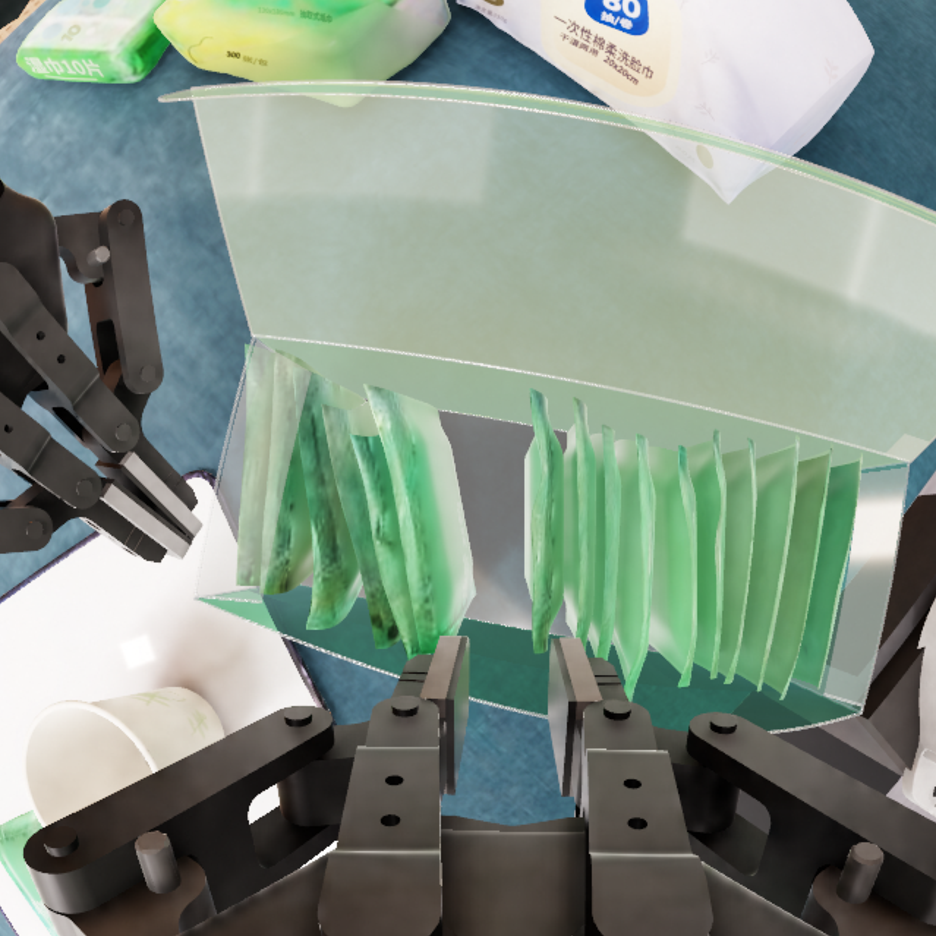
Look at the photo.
Operator: Across and up/down, how far is the yellow green tissue pack located at [390, 8] from where the TCP is pointing (cm)? Positive means right and down.
Robot: -5.8, -27.3
Operator: Identify whether the lavender tissue pack located at [607, 2] is left or right of the gripper in the image.
Robot: right
Operator: L/R offset to the green packet located at [538, 577] from the tips (cm)? Count right as positive.
Robot: 1.0
